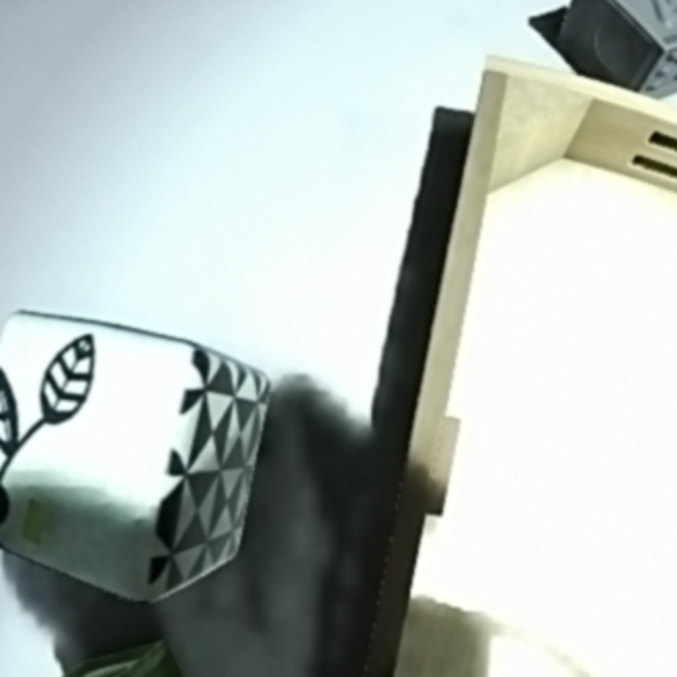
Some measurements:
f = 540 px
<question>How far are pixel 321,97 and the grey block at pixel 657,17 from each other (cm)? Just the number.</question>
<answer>15.6</answer>
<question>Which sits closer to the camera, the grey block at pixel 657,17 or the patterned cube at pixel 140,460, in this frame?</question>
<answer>patterned cube</answer>
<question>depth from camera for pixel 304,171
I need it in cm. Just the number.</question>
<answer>23.7</answer>
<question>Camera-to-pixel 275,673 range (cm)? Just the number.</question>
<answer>19.8</answer>
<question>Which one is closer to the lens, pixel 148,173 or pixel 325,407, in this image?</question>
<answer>pixel 325,407</answer>
